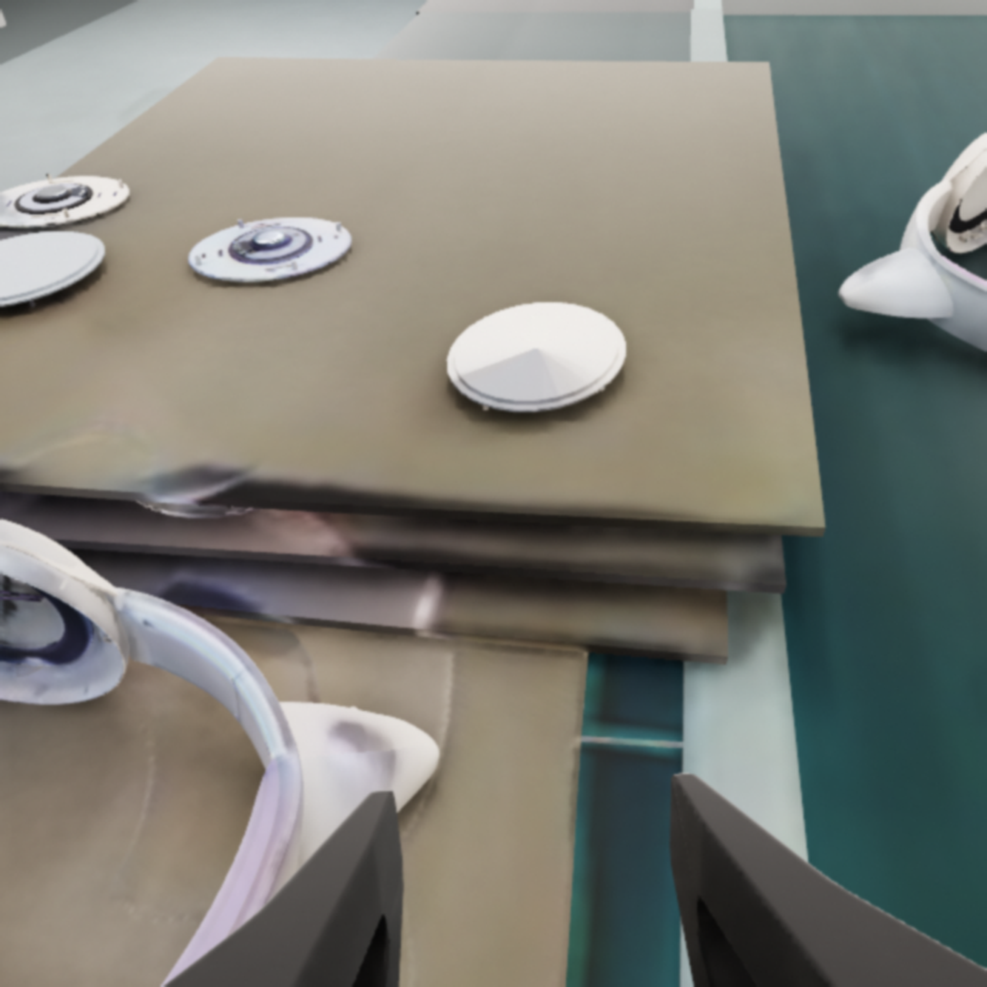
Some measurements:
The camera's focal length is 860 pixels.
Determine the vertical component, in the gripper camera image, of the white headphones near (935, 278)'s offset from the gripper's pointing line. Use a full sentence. In the end effector frame, the vertical misalignment between the approach axis and the white headphones near (935, 278) is 1.1 inches up.
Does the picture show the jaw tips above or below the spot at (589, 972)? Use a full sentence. The jaw tips appear above the spot at (589, 972) in the picture.
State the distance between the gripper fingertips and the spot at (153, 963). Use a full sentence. From the end effector fingertips to the spot at (153, 963) it is 7.1 inches.
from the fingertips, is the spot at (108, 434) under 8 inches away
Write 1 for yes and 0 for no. 0
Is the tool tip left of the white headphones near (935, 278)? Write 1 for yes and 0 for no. 1
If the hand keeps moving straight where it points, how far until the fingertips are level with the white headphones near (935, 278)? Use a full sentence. Ignoring sideways offset, the white headphones near (935, 278) are ahead of the fingertips along the gripper's pointing direction by 14.5 inches.
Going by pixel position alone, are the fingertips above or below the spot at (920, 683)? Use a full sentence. The fingertips appear below the spot at (920, 683) in the image.
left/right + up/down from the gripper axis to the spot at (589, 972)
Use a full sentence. For a straight-on approach to the spot at (589, 972), shift the end effector 0.9 inches to the right and 4.9 inches down.
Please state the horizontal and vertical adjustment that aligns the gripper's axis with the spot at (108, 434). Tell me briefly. Move 6.4 inches to the left and 0.9 inches down.
